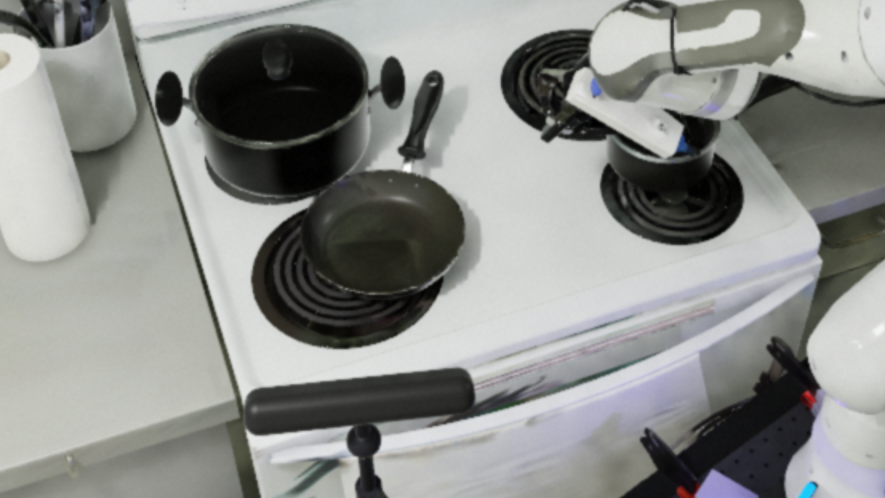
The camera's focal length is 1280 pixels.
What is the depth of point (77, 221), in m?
1.586
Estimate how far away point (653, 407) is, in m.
1.621
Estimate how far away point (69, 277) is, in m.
1.567
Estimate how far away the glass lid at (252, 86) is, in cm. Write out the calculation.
Physical size ~ 22.8 cm
Edge pixels: (189, 86), (368, 86)
Size in the image = 368 - 189 = 179 px
Depth = focal length * physical size / size in the image = 1280 * 22.8 / 179 = 163.0 cm
